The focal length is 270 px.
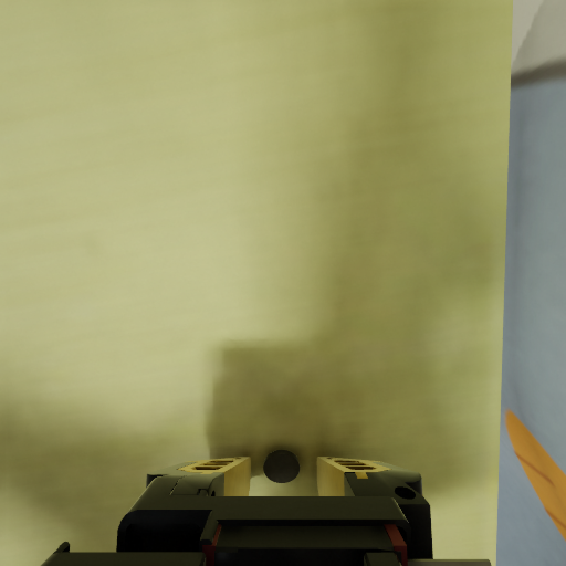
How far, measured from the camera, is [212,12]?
0.099 metres

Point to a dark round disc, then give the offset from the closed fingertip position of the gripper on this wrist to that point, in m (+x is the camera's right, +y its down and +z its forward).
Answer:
[281, 463], offset (-0.001, -0.006, -0.003)

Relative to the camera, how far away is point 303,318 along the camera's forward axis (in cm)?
12.7

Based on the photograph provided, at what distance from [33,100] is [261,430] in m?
0.174

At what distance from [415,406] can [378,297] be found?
2.43 inches

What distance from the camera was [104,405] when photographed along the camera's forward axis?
13.8 centimetres

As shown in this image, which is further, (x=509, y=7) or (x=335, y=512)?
(x=509, y=7)

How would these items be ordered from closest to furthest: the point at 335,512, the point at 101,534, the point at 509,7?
1. the point at 335,512
2. the point at 509,7
3. the point at 101,534

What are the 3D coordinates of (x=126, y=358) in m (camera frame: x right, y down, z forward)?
(-0.076, 0.037, 0.132)

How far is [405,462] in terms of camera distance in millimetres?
146

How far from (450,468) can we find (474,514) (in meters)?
0.037

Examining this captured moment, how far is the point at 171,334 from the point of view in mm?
129

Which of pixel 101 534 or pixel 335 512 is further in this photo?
pixel 101 534

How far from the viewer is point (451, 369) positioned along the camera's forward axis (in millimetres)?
133

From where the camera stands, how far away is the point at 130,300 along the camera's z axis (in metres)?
0.125

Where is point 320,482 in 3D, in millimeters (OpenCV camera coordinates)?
(19, 100, 137)

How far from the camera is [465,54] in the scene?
10.2 cm

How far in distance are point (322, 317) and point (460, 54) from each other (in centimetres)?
11.5
